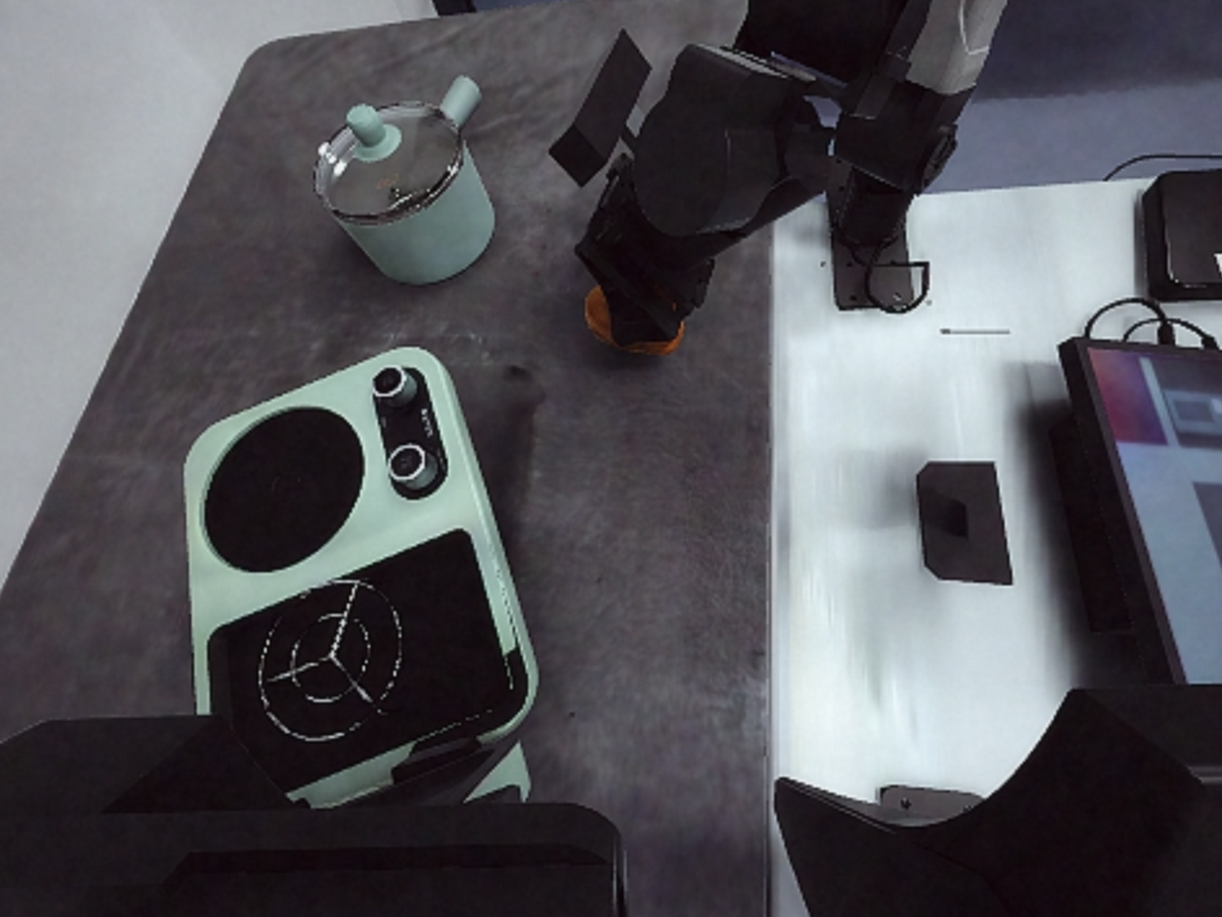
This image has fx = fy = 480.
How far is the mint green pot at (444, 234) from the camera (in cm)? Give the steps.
Real size ≈ 14.6 cm
Edge pixels: (365, 252), (486, 193)
Apparent size = √((486 - 365)² + (252 - 193)²) = 135 px
Distance = focal length × real size / apparent size = 480 × 14.6 / 135 = 51.9 cm
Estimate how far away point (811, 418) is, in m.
0.44
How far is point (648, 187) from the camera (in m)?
0.24
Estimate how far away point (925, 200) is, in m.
0.49
